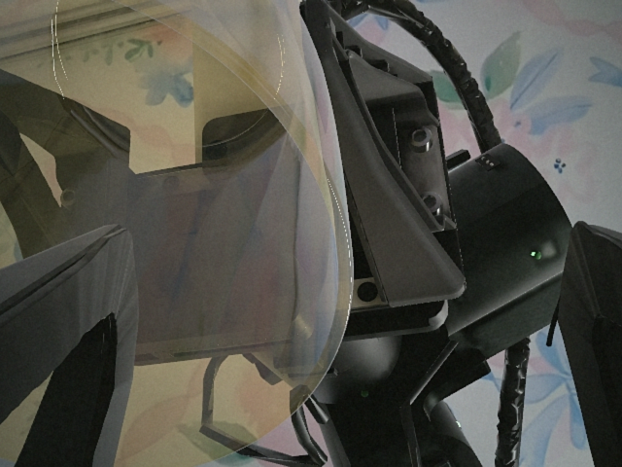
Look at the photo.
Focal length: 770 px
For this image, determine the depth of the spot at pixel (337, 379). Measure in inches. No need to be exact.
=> 11
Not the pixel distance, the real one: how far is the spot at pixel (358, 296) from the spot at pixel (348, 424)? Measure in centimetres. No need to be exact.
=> 11
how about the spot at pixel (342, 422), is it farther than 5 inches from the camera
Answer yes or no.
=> yes
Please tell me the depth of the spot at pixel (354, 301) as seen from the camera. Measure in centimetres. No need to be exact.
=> 22
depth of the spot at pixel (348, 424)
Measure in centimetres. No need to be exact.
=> 31
